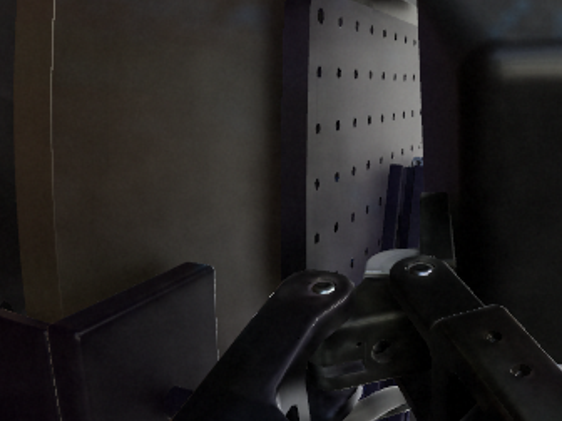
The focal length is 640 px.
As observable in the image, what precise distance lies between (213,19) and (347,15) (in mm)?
107

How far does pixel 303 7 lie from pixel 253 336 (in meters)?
0.196

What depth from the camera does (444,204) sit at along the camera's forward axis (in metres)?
0.150

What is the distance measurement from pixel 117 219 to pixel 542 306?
12.0 centimetres

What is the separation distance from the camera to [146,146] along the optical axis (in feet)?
0.643

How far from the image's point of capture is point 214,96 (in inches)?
9.03

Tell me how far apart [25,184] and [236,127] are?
3.91 inches

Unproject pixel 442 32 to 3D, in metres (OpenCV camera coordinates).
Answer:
(0.038, -0.042, 0.145)

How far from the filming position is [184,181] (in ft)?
0.714

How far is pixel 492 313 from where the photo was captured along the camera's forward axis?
0.096 meters

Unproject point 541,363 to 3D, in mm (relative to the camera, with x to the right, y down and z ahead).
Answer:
(36, 22, 83)

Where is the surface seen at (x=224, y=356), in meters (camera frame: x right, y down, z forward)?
(-0.009, 0.023, 0.100)

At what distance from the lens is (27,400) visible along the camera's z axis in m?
0.164

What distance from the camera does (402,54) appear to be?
16.03 inches

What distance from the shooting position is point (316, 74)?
0.921ft

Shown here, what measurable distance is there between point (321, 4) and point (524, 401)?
233 millimetres

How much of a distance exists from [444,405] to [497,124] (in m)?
0.054

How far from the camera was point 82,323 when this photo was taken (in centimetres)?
15.6
